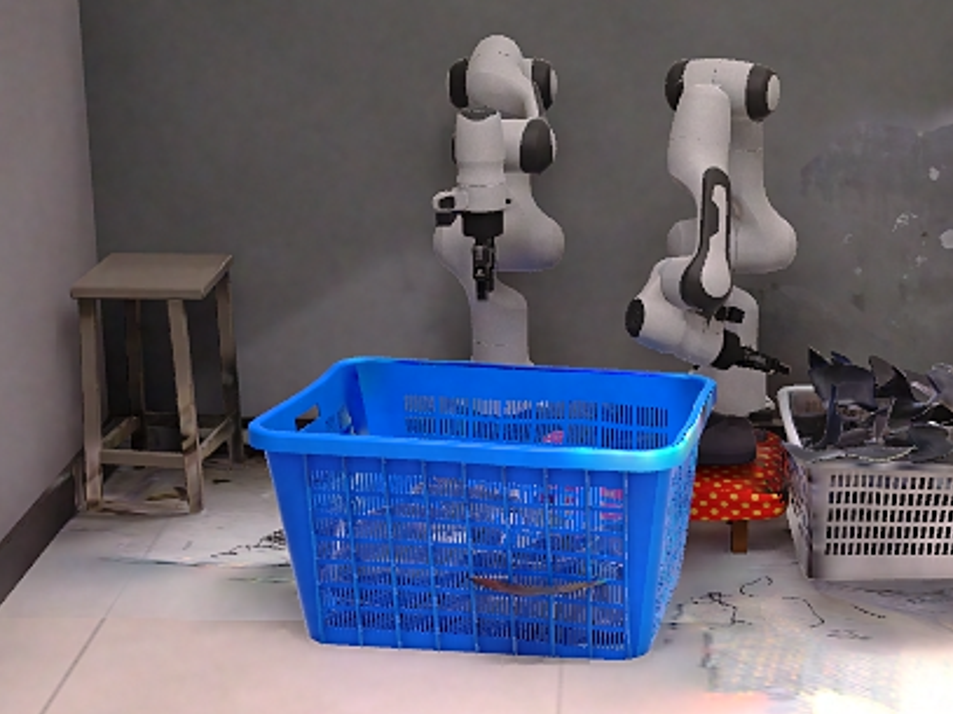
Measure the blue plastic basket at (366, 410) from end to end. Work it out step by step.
True size ~ 68.2 cm
Opposite edges: (276, 496), (688, 518)
Size in the image = sqrt((688 - 276)**2 + (518 - 496)**2) = 413 px
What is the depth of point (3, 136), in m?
3.668
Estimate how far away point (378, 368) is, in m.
3.781
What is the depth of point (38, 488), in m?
3.904
